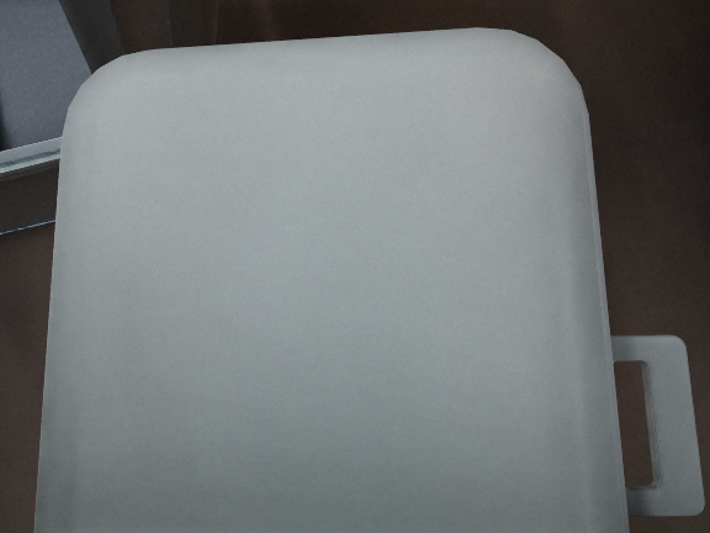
Report the depth value at the spot at pixel (518, 254). Measure in centimetres.
Answer: The spot at pixel (518, 254) has a depth from the camera of 6.4 cm.
Please determine whether the spot at pixel (536, 28) is closer to the camera than the spot at pixel (285, 146). (yes/no)
Answer: no
More than 17 cm between the camera and the spot at pixel (142, 22)? (yes/no)
Answer: no
Is the camera more than 4 cm away from the spot at pixel (469, 362)? (yes/no)
Answer: yes
Would you say the spot at pixel (593, 325) sits under 10 cm away from the camera? (yes/no)
Answer: yes
Where along the depth axis is the spot at pixel (165, 526), counting from the camera? Measure in centimetres.
Answer: The distance from the camera to the spot at pixel (165, 526) comes out to 6.0 cm.
How far is it from the spot at pixel (285, 146) over to the spot at pixel (142, 22)? Measure in centimetres.
Answer: The distance from the spot at pixel (285, 146) to the spot at pixel (142, 22) is 8.8 cm.
